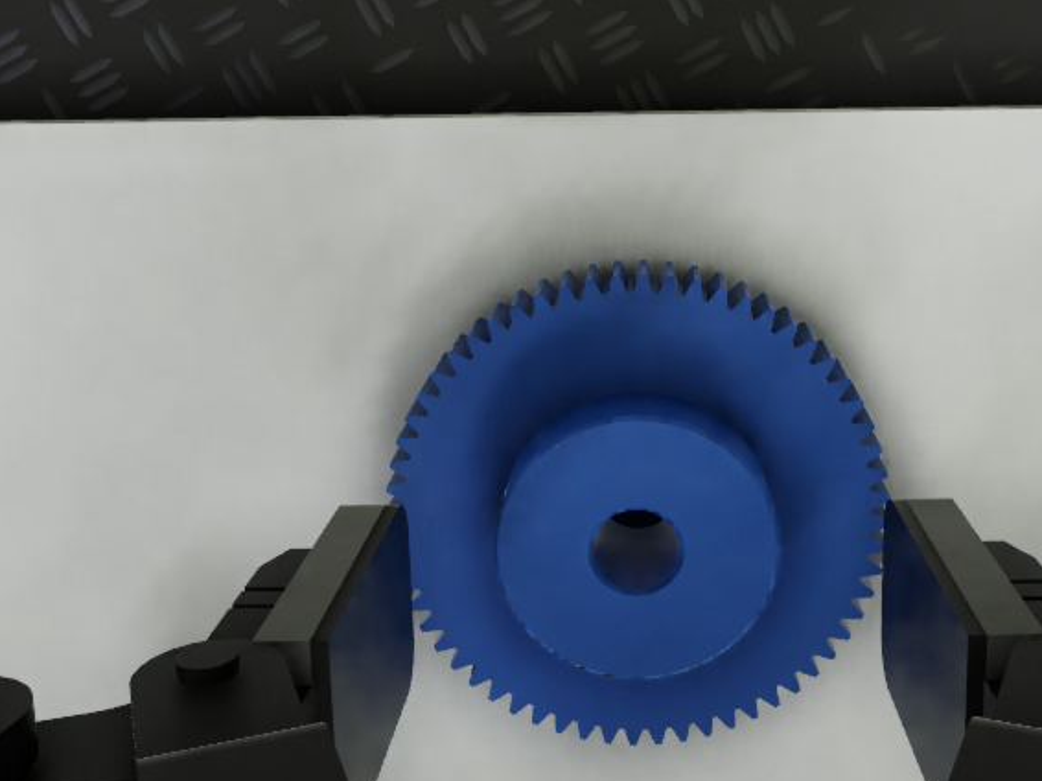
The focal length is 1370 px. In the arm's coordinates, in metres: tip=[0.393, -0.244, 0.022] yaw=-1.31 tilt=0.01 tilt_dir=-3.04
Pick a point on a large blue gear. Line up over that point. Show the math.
Large blue gear: at (740, 551)
Going straight down, the gripper lands at: (644, 500)
Error right in the picture ~ 0.011 m
Error up in the picture ~ 0.001 m
Picture right, in the arm's axes = (cos(yaw), sin(yaw)) = (cos(-1.31), sin(-1.31)) = (0.258, -0.966)
Picture up, in the arm's axes = (-sin(yaw), cos(yaw)) = (0.966, 0.258)
Move = error right * picture right + error up * picture up = 0.011 * (0.258, -0.966) + 0.001 * (0.966, 0.258) = (0.004, -0.010) m
New position = tip + move = (0.393, -0.244) + (0.004, -0.010) = (0.397, -0.254) m
Distance to move = sqrt(0.004**2 + (-0.010)**2) = 0.011 m
Lined up to begin with (within 0.02 m)? 0.011 < 0.02, so yes
